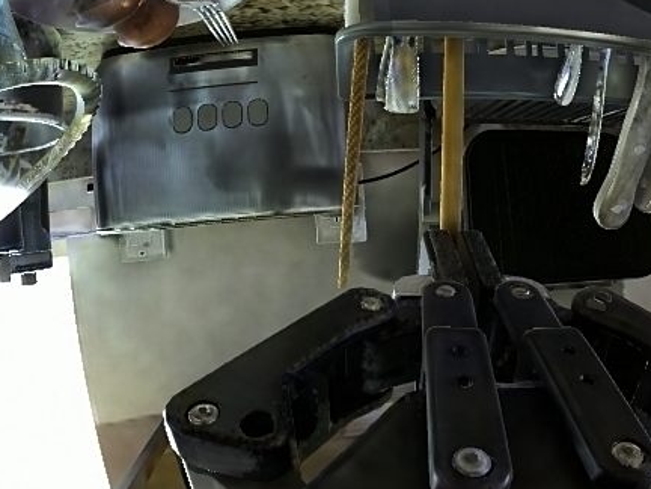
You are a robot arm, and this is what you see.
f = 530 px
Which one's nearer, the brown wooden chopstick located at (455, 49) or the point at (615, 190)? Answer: Should be the brown wooden chopstick located at (455, 49).
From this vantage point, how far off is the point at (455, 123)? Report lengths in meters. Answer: Somewhere near 0.163 m.
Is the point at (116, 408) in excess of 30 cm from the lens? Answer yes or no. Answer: yes
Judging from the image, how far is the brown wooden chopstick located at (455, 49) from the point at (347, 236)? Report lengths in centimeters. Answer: It's about 7.2 cm.
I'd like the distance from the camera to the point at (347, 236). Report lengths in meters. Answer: Roughly 0.161 m from the viewpoint.
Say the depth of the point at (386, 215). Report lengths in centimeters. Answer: Somewhere near 76.2 cm.
